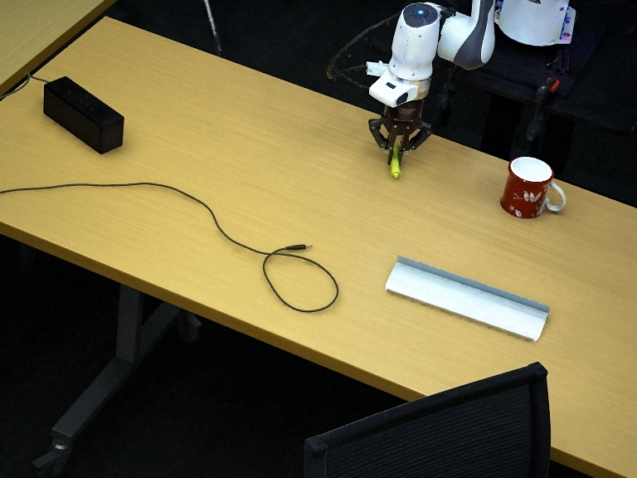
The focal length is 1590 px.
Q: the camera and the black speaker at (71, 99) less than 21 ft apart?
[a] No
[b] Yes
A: [b] Yes
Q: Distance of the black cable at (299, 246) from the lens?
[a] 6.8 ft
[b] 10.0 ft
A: [b] 10.0 ft
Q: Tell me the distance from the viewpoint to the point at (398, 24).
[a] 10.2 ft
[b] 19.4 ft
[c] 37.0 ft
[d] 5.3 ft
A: [a] 10.2 ft
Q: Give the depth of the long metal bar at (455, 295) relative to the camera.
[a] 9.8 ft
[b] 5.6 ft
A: [a] 9.8 ft
